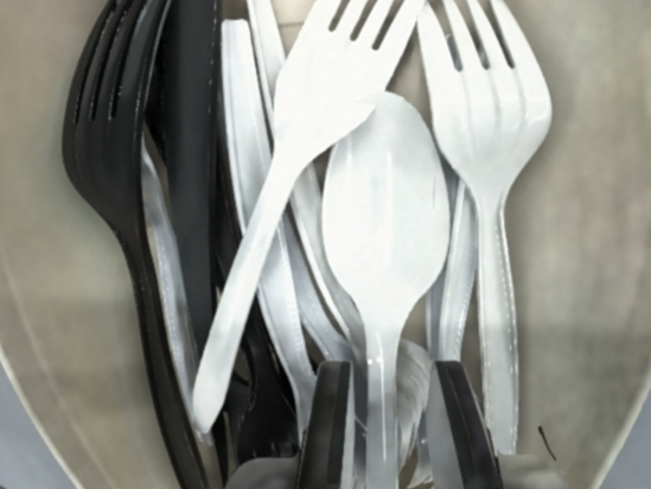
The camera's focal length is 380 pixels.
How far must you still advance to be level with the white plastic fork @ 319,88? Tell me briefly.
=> Something like 19 mm.
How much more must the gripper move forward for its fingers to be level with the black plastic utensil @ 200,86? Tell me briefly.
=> Around 9 mm to go.
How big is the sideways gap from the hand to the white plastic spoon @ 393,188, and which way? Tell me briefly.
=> For the white plastic spoon @ 393,188: 1 mm to the right.
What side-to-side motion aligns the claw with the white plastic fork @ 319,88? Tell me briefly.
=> 16 mm to the left, approximately.
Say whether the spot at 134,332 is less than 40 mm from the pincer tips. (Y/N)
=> N.
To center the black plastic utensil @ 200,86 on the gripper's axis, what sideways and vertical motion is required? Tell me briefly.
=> 40 mm to the left and 69 mm up should do it.
